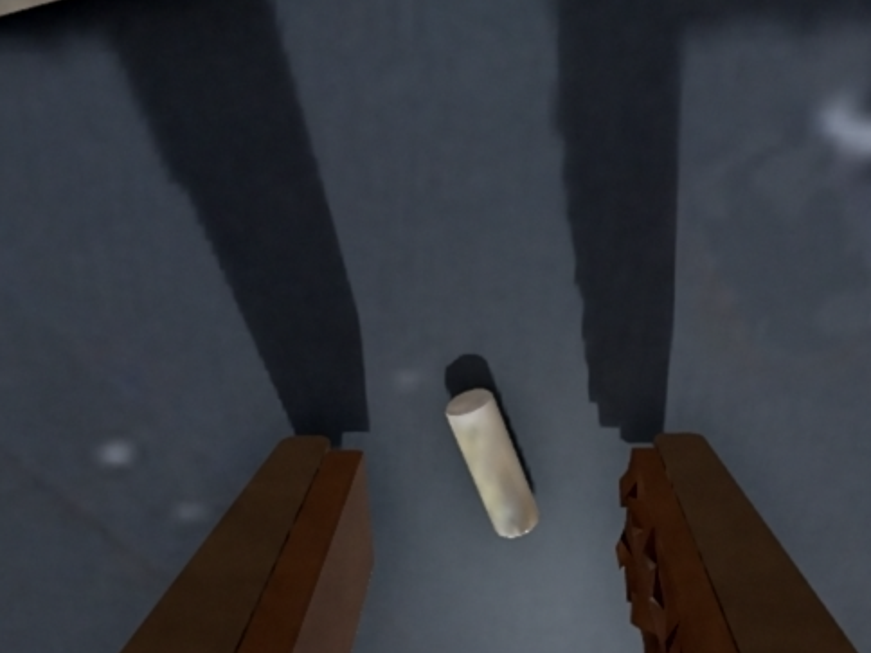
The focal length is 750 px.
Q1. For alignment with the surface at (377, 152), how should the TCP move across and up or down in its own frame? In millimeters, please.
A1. 10 mm to the left, 29 mm up

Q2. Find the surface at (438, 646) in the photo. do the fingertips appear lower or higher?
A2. higher

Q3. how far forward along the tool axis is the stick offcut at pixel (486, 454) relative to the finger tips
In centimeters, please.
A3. 0.5 cm

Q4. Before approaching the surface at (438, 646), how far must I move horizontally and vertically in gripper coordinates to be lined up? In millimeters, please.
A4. 6 mm to the left, 26 mm down

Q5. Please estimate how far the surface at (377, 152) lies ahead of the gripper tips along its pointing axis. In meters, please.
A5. 0.010 m

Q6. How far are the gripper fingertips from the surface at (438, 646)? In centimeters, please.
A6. 2.8 cm

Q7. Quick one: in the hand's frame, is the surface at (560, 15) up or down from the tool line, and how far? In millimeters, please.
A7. 40 mm up

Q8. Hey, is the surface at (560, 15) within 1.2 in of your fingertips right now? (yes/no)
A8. no

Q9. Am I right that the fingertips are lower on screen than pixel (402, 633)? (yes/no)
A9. no

